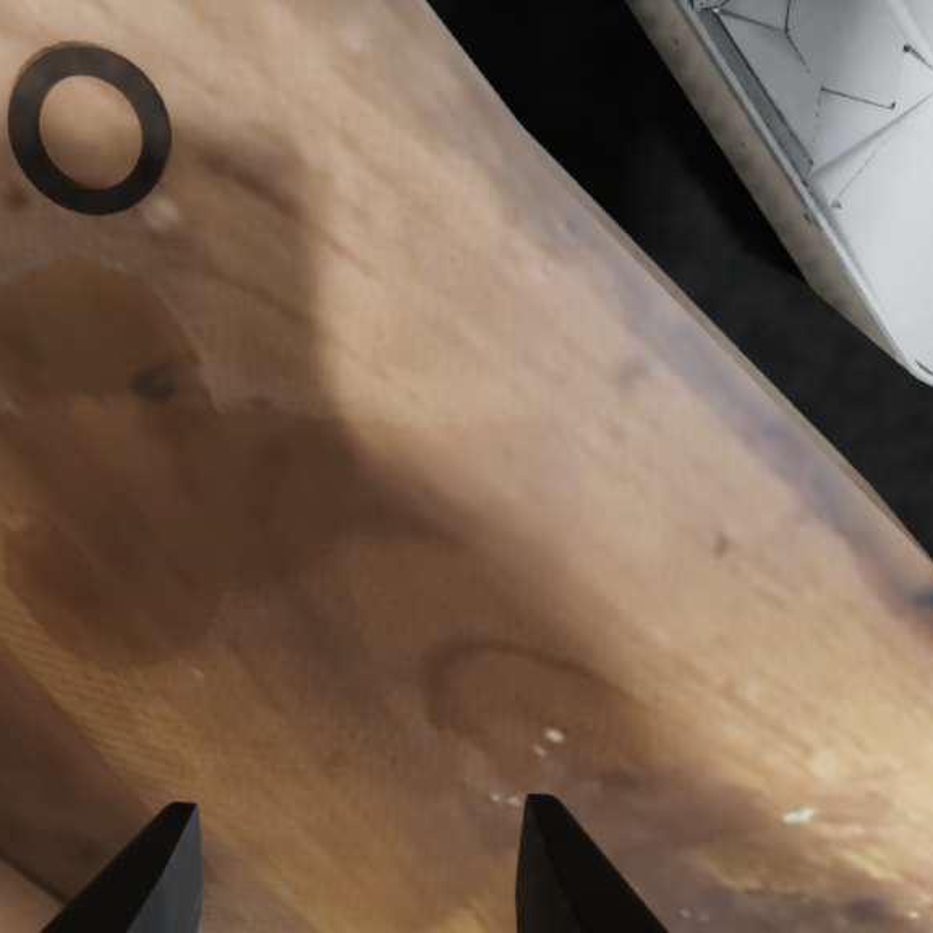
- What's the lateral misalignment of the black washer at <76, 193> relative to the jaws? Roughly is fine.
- Left by 0.04 meters
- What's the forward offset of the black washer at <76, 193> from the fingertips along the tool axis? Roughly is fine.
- 0.05 meters
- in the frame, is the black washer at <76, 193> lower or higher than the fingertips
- Higher
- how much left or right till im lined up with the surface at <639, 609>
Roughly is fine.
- Right by 0.04 meters
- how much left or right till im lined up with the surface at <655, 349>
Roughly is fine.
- Right by 0.04 meters
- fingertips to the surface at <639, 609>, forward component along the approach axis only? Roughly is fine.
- 0.05 meters
